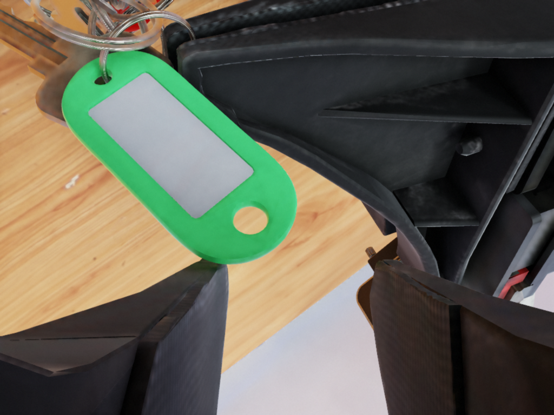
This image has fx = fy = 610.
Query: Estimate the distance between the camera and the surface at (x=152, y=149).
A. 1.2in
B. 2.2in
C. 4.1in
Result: C
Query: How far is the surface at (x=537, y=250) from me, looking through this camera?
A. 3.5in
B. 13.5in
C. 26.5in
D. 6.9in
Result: D
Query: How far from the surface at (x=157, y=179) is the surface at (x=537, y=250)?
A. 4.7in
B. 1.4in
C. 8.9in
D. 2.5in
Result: A
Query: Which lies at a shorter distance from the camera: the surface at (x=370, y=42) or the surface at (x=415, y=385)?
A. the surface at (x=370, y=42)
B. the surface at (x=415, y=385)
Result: B
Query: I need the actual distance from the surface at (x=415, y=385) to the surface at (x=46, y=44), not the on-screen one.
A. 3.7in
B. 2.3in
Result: A
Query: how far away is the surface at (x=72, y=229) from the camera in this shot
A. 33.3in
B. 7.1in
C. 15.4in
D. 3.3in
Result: C
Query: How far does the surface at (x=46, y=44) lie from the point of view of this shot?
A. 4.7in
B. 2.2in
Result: A
